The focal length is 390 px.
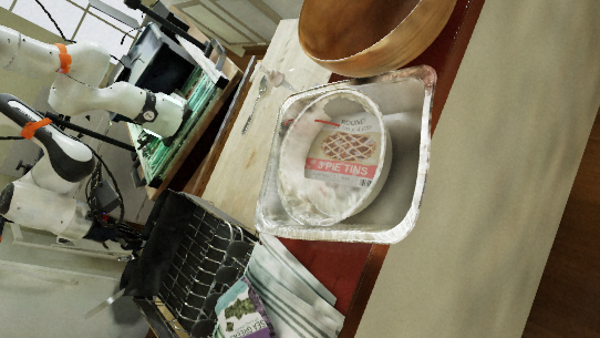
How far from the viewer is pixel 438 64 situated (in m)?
0.589

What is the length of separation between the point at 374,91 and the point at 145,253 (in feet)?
2.604

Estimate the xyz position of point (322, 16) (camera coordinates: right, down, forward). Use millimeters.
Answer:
(42, -284, 708)

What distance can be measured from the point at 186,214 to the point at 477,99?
0.824 meters

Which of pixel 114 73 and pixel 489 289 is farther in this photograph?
pixel 114 73

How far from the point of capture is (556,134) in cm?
111.6

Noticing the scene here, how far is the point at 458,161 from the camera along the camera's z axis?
2.528 feet

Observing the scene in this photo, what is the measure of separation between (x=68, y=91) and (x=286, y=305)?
1.018 metres

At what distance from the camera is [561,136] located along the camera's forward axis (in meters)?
1.152

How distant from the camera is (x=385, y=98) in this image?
0.604 m

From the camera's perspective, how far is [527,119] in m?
0.953

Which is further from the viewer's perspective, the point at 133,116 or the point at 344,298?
the point at 133,116

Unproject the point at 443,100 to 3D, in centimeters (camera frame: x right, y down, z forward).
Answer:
(22.7, -10.9, 59.6)

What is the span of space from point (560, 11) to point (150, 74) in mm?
1361

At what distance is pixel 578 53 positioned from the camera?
3.601 ft

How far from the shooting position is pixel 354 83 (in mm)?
619

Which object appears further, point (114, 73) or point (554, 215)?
point (114, 73)
